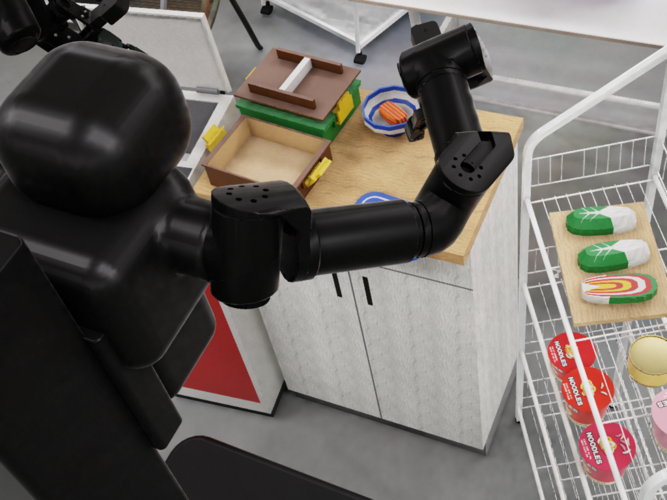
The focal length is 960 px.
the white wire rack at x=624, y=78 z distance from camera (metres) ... 1.61
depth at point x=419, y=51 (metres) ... 1.43
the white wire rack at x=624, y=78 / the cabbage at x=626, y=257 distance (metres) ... 0.30
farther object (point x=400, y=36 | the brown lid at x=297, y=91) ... point x=400, y=36
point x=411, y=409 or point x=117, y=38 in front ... point x=117, y=38
